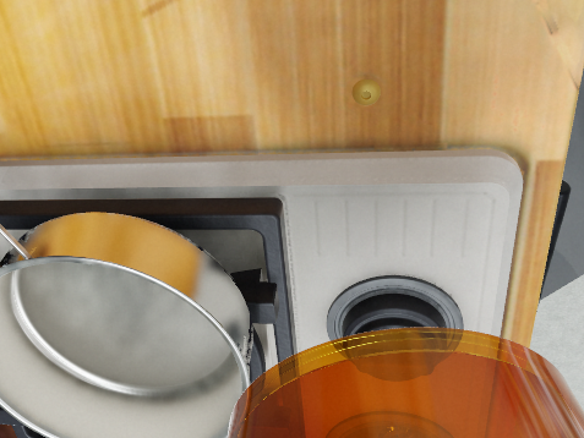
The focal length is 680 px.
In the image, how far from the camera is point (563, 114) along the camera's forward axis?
226mm

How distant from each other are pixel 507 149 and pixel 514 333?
8.7cm

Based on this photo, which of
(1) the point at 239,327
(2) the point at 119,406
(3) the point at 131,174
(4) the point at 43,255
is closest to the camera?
(4) the point at 43,255

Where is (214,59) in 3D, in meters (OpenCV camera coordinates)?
(-0.026, -0.053, 0.225)

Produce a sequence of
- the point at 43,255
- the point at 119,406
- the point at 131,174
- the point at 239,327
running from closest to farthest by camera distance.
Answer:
the point at 43,255, the point at 239,327, the point at 131,174, the point at 119,406

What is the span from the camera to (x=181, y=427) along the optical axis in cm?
25.7

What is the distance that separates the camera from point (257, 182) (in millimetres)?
239

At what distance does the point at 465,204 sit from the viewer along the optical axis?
235mm

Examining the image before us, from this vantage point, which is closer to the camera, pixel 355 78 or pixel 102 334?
pixel 355 78

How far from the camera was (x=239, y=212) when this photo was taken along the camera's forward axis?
0.766 feet

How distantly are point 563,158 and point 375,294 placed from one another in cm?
8.0

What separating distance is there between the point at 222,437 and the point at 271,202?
0.09 meters

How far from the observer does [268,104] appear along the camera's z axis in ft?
0.77

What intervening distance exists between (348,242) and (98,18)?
0.12 meters

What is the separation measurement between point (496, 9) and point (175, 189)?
11.9 cm

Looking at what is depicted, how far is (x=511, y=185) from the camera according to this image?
232mm

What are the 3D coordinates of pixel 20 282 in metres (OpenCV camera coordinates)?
(-0.101, 0.023, 0.244)

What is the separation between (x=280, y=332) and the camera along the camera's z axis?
0.866 feet

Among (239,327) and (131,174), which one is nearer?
(239,327)

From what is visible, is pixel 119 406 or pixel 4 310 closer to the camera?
pixel 4 310

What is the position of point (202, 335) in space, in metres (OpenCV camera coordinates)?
(-0.034, 0.044, 0.251)

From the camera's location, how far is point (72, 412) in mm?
260

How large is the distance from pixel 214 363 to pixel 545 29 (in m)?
0.16
